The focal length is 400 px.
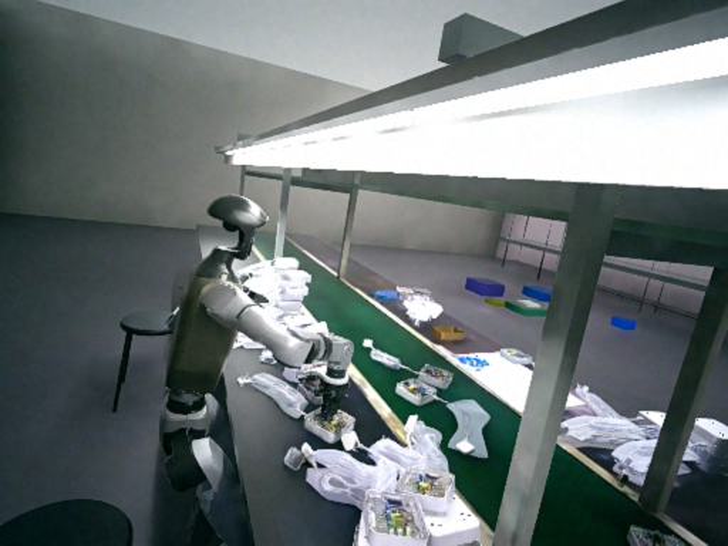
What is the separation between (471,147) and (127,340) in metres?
2.14

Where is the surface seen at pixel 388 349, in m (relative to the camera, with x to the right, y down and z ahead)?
(0.100, 0.305, 1.611)

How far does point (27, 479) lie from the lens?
1627 mm

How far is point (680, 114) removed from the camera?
0.33 metres

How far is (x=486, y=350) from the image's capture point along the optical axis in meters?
1.76

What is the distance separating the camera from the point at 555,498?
0.90 meters

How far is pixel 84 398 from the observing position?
220.5 centimetres

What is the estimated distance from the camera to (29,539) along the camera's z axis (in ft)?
2.99

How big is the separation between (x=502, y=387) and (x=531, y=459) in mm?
788

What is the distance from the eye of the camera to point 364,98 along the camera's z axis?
0.69m

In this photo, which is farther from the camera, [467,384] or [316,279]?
[316,279]

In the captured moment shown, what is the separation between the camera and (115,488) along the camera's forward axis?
5.417 ft

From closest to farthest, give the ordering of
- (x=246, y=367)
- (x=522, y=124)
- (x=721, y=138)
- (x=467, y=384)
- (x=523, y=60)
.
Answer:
(x=721, y=138)
(x=523, y=60)
(x=522, y=124)
(x=246, y=367)
(x=467, y=384)

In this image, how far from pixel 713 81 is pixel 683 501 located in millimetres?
1061

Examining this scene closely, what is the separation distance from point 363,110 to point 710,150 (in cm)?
50.6

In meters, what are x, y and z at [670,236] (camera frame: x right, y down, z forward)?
(0.397, -0.047, 0.520)

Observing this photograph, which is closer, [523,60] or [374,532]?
[523,60]

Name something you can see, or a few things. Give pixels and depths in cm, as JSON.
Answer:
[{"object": "white sheet", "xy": [502, 376], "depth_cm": 150.4}]
